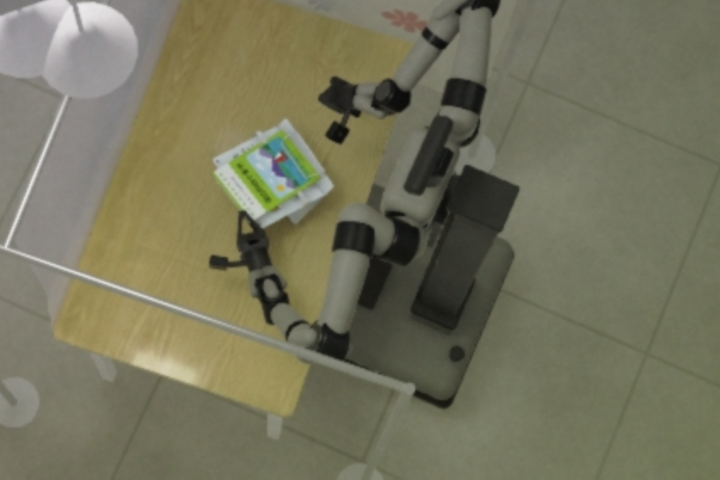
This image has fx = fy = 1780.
(1) For this image, determine the depth of the white folding book stand. (Unit: metres) Tell me briefly.
Solution: Its depth is about 4.16 meters.
(2) 0.07 meters: is the green book @ (x=262, y=174) wider than that? Return a boolean.
Solution: True
(3) depth of the green book @ (x=262, y=174)
(Unit: metres) Tell me briefly.
Solution: Its depth is about 4.14 meters.
